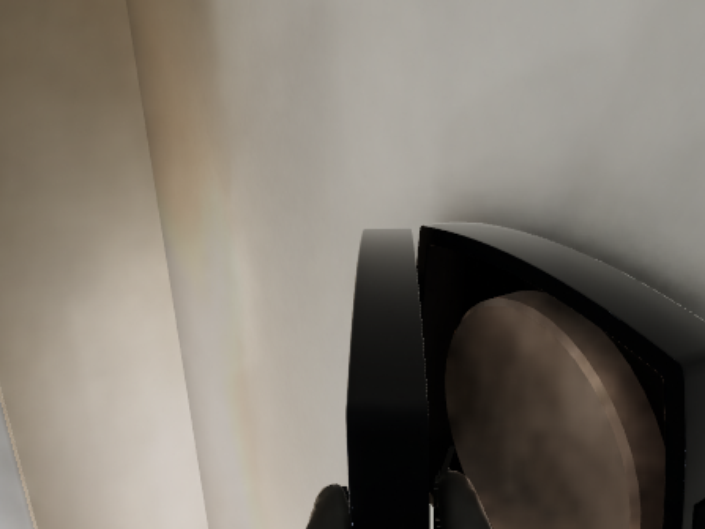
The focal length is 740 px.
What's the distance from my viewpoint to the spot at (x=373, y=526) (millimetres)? Close to 82 millimetres.
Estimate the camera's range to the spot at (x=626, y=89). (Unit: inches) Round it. About 4 inches.
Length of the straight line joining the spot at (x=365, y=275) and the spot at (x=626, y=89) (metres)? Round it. About 0.05 metres.
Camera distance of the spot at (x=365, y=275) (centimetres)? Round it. Approximately 11 centimetres.
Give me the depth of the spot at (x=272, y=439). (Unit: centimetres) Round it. Roughly 28 centimetres from the viewpoint.
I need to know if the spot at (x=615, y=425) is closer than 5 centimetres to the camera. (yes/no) No
